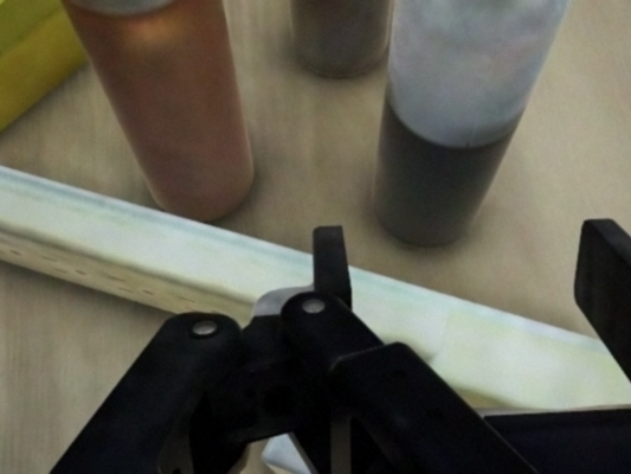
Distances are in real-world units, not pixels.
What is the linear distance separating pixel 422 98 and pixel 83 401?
0.181 metres

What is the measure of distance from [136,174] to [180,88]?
0.359 ft

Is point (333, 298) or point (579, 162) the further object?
point (579, 162)

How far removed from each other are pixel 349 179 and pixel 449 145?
100 mm

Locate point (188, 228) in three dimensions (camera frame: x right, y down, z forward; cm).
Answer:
(-4.7, -0.3, 26.4)

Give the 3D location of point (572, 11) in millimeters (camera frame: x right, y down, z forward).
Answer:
(133, -116, 368)

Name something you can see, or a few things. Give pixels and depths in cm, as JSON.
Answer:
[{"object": "bottle", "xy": [458, 140], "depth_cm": 22.9}]

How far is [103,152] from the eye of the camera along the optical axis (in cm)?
33.7

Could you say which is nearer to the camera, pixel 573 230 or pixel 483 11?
pixel 483 11

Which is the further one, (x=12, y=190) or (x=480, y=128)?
(x=12, y=190)

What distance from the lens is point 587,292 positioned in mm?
164

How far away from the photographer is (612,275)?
0.150 m

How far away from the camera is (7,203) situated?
270mm

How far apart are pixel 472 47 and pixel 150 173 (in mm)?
146

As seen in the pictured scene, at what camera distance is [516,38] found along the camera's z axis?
18.7 cm

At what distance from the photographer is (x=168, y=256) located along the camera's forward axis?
0.852ft

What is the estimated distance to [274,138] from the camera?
339 mm

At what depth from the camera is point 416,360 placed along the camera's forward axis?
10.0 centimetres
